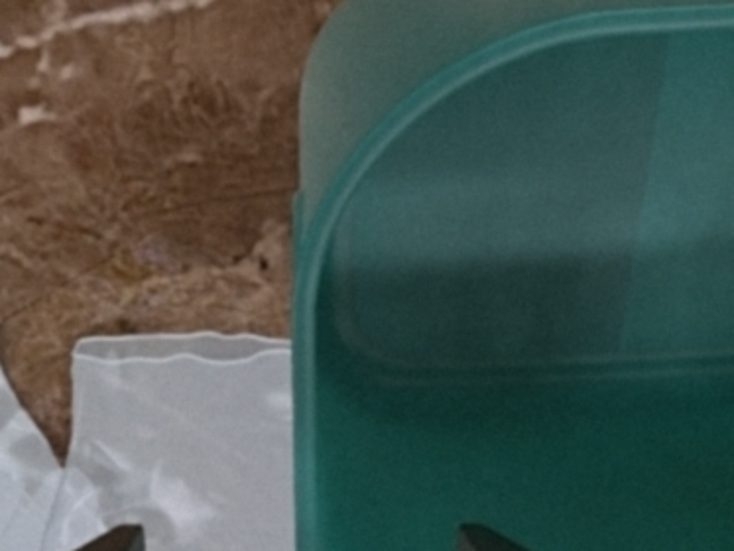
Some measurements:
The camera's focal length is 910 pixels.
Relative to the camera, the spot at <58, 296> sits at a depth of 34.5 centimetres.
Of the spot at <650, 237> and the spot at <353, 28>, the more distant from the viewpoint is the spot at <650, 237>.
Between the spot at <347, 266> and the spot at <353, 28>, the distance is 10.5 centimetres.
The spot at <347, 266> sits 30.1 centimetres from the camera.
